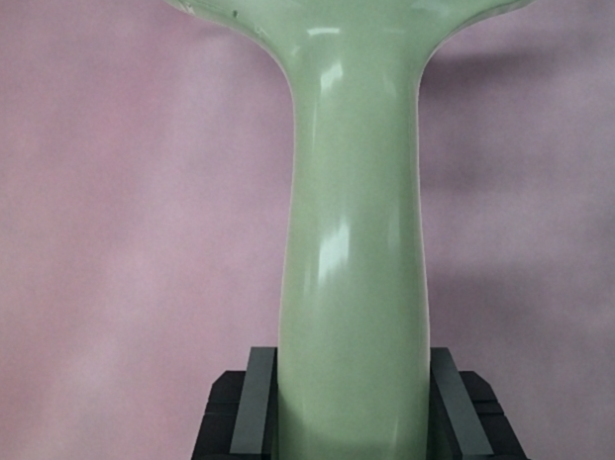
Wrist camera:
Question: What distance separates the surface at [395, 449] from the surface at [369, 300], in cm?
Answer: About 2.8 cm apart.

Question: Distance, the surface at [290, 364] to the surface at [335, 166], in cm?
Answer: About 3.6 cm.

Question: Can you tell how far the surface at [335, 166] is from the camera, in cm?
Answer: The camera is 11.0 cm from the surface at [335, 166].

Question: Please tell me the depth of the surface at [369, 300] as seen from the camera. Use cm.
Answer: Looks like 10.9 cm.

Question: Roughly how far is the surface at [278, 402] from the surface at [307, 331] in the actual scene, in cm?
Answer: Best guess: 1.7 cm.

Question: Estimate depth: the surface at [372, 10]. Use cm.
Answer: Depth: 11.6 cm.

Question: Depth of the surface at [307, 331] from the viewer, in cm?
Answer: It's 11.1 cm away.

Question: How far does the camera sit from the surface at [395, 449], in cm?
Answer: Its depth is about 11.3 cm.

